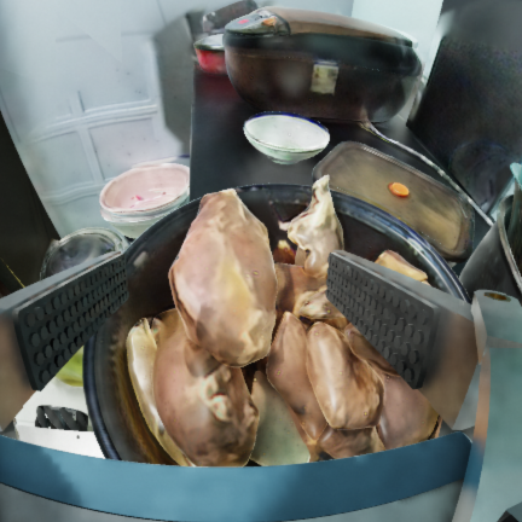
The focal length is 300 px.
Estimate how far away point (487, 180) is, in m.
0.337
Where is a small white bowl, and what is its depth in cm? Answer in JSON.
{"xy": [305, 138], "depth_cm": 40.2}
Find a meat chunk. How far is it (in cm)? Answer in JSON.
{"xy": [221, 318], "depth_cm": 17.0}
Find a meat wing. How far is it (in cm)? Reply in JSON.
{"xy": [324, 232], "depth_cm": 23.5}
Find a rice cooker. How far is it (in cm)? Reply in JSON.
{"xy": [302, 76], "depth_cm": 39.6}
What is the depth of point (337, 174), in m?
0.305
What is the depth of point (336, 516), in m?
0.014
